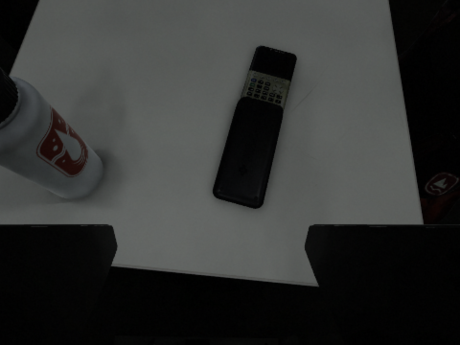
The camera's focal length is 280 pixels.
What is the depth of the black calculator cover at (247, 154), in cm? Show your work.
Physical size ≈ 19.4 cm
Endpoints: (236, 204), (261, 100)
Size in the image = √((261 − 236)² + (204 − 100)²) = 107 px
Depth = focal length × physical size / size in the image = 280 × 19.4 / 107 = 50.8 cm
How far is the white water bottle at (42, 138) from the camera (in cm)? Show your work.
Physical size ≈ 8.4 cm
Endpoints: (9, 169), (64, 119)
Size in the image = √((64 − 9)² + (169 − 119)²) = 74 px
Depth = focal length × physical size / size in the image = 280 × 8.4 / 74 = 31.8 cm
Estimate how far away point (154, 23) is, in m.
0.593
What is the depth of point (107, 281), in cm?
109.1
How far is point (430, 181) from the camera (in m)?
0.633
